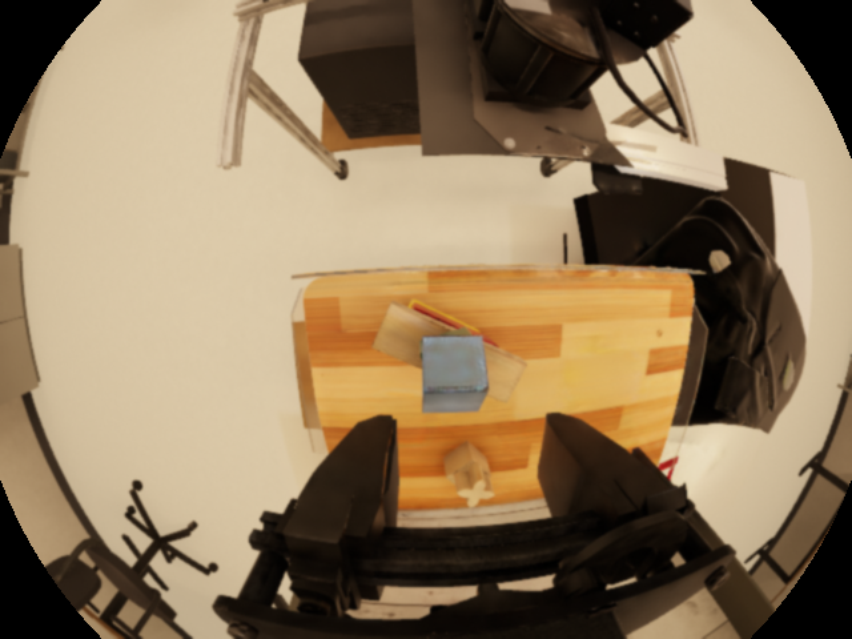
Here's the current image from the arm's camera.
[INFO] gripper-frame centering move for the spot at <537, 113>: 7 centimetres right and 18 centimetres up.
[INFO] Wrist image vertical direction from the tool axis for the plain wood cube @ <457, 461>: Down.
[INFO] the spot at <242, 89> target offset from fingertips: 21 centimetres left, 25 centimetres up and 19 centimetres forward.
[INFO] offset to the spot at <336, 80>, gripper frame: 13 centimetres left, 31 centimetres up and 29 centimetres forward.
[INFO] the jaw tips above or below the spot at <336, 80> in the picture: Below.
